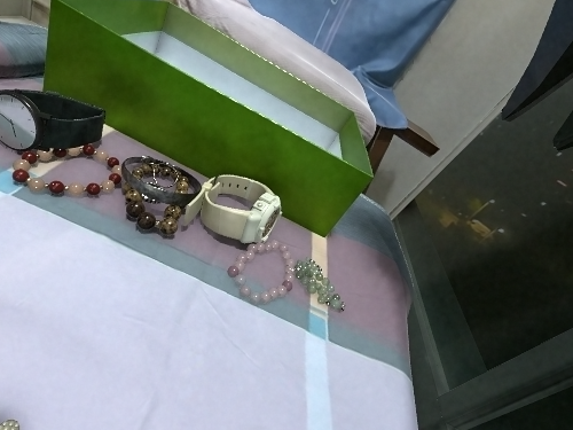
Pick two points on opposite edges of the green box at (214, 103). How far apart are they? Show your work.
Real span ≈ 27.2 cm
Endpoints: (49, 16), (367, 185)
Span in the image = √((367 - 49)² + (185 - 16)²) = 360 px
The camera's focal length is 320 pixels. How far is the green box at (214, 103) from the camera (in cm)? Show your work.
Distance from the camera = focal length × real span / span in the image = 320 × 27.2 / 360 = 24.2 cm
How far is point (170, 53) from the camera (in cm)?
42.8
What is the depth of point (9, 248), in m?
0.159
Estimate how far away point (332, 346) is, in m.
0.212
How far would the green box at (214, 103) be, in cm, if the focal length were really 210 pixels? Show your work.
Distance from the camera = focal length × real span / span in the image = 210 × 27.2 / 360 = 15.9 cm
